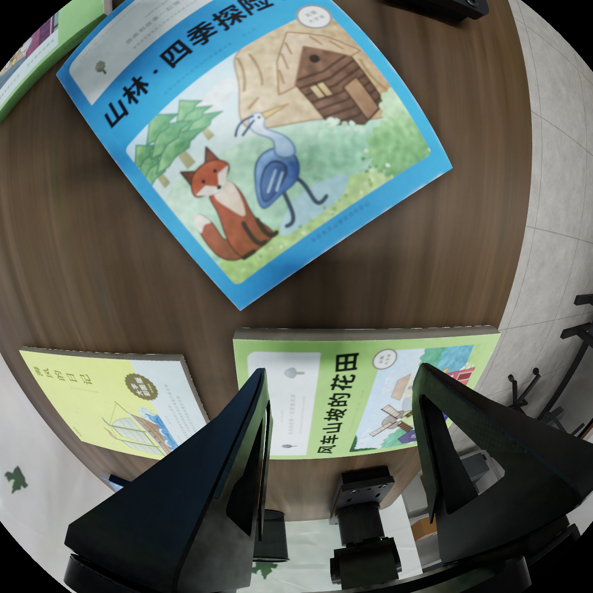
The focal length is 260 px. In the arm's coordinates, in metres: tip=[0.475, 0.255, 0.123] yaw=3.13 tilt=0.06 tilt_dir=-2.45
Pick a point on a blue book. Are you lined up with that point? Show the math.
Blue book: at (299, 82)
Spot straight below the gripper: (320, 296)
Error right in the picture ≈ -0.013 m
Error up in the picture ≈ 0.123 m
Picture right, in the arm's axes = (cos(yaw), sin(yaw)) = (cos(3.13), sin(3.13)) = (-1.000, 0.012)
Picture up, in the arm's axes = (-sin(yaw), cos(yaw)) = (-0.012, -1.000)
Move = error right × picture right + error up × picture up = -0.013 × (-1.000, 0.012) + 0.123 × (-0.012, -1.000) = (0.012, -0.123) m
Target = tip + move = (0.475, 0.255) + (0.012, -0.123) = (0.487, 0.132) m
Distance to move = √(0.012² + (-0.123)²) = 0.124 m
Lined up (within 0.02 m)? 0.124 ≥ 0.02, so no
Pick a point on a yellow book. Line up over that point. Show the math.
Yellow book: at (123, 419)
Spot straight below the gripper: (320, 296)
Error right in the picture ≈ -0.195 m
Error up in the picture ≈ -0.130 m
Picture right, in the arm's axes = (cos(yaw), sin(yaw)) = (cos(3.13), sin(3.13)) = (-1.000, 0.012)
Picture up, in the arm's axes = (-sin(yaw), cos(yaw)) = (-0.012, -1.000)
Move = error right × picture right + error up × picture up = -0.195 × (-1.000, 0.012) + (-0.130) × (-0.012, -1.000) = (0.197, 0.128) m
Target = tip + move = (0.475, 0.255) + (0.197, 0.128) = (0.672, 0.383) m
Distance to move = √(0.197² + 0.128²) = 0.235 m
Already lined up (within 0.02 m)? 0.235 ≥ 0.02, so no
